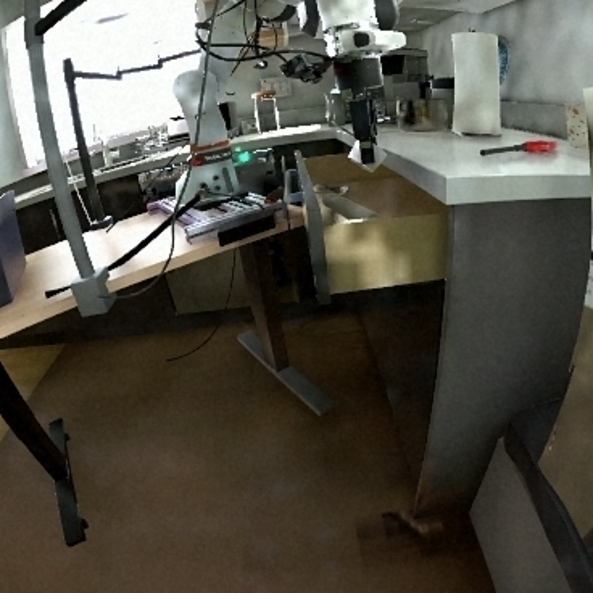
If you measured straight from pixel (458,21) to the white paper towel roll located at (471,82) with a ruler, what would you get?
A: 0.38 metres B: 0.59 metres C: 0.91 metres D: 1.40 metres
C
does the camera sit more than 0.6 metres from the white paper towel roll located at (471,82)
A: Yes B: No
A
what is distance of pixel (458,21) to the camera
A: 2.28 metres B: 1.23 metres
B
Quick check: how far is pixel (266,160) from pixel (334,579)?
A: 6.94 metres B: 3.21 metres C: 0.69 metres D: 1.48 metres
D
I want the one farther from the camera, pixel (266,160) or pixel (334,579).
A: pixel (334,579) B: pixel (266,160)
B
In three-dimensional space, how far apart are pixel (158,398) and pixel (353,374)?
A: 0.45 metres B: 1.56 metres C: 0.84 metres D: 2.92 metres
C
